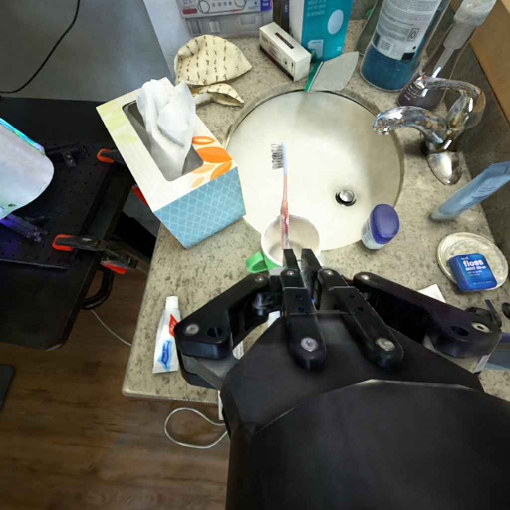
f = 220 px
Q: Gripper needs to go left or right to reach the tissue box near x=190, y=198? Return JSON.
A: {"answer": "left"}
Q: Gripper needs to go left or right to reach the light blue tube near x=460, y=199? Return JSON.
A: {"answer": "right"}
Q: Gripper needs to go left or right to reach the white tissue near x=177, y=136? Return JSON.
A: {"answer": "left"}
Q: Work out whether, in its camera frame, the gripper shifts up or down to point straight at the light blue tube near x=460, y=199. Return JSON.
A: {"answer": "up"}
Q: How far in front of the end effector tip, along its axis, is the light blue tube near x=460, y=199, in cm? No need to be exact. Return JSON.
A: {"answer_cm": 16}
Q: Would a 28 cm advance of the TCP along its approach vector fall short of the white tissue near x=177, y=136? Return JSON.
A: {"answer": false}
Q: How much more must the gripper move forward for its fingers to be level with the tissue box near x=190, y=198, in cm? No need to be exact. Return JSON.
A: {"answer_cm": 13}
